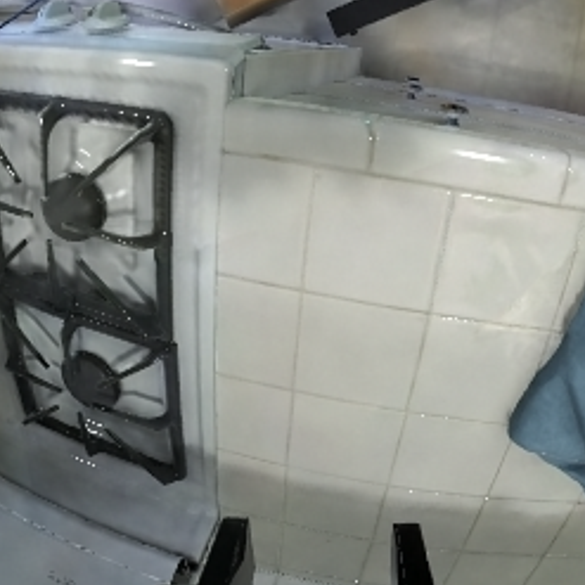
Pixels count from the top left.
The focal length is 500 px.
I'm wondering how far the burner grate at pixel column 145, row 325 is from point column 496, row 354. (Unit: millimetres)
The distance is about 333 mm.
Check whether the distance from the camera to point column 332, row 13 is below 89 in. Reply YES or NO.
YES
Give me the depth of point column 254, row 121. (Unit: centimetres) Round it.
Roughly 38 cm.
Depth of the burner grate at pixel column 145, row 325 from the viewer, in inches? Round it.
That's 19 in.
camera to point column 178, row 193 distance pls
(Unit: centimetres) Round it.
Looks like 44 cm.
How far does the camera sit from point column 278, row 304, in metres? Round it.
Maybe 0.45 m.
